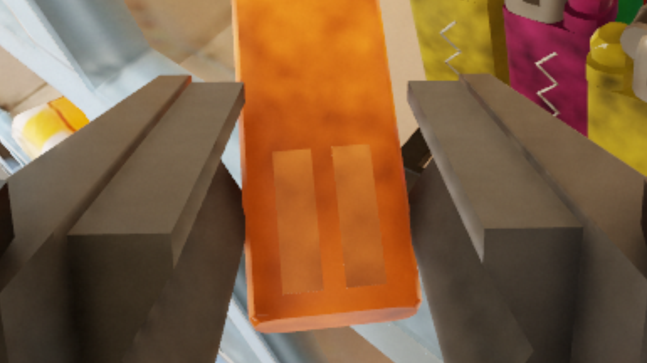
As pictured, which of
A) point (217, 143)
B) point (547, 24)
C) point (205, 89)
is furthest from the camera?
point (547, 24)

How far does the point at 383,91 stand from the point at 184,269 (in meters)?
0.05

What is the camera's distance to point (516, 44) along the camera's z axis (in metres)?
0.17

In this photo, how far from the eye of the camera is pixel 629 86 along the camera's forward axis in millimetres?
140

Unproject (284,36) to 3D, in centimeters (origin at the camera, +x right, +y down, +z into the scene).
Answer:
(-0.6, -2.2, 11.7)

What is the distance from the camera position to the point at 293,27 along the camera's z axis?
11.8cm

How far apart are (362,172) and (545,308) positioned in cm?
5.2

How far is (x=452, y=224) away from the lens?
9.1 cm

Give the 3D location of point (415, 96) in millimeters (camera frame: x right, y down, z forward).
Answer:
(12, -11, 99)

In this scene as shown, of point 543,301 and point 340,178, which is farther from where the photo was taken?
point 340,178

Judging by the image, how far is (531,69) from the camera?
0.559 ft

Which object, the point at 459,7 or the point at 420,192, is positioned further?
the point at 459,7

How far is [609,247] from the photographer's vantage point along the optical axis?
0.169 ft

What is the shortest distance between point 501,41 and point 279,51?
78 mm

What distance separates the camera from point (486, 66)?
0.18 m

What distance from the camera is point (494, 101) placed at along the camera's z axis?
9.2cm

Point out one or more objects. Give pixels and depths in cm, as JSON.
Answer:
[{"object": "orange lighter", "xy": [291, 22], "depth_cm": 11.8}]
